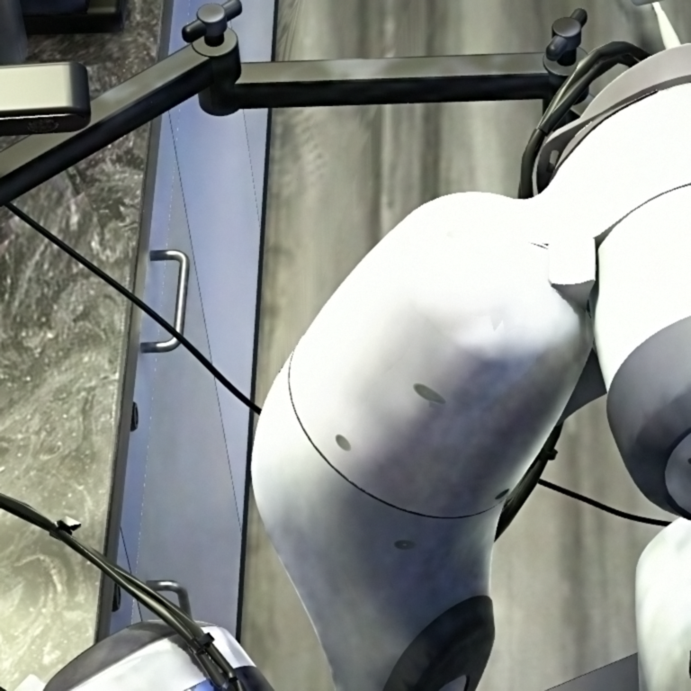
Q1. Please tell me the depth of the spot at pixel <567, 247> as seen from the camera. Roughly is fine.
A1. Roughly 3 ft.

Q2. Which is nearer to us in this shot, the spot at pixel <249, 453> or the spot at pixel <458, 87>?
A2. The spot at pixel <458, 87> sits closer.

Q3. Range to the spot at pixel <232, 354>? Roughly is fine.
A3. 9 ft, roughly.

Q4. Compared with the spot at pixel <183, 353>, is the spot at pixel <97, 435> closer to the camera?
A4. yes

Q5. 20 ft: is the spot at pixel <55, 54> farther than that from the camera?
A5. no

Q6. How far do you reckon the spot at pixel <249, 453> is from the spot at pixel <567, 247>? Roughly is fine.
A6. My estimate is 6 ft.

Q7. distance the spot at pixel <232, 354> and the spot at pixel <55, 54>
Roughly is fine.
A7. I'd say 2 ft.

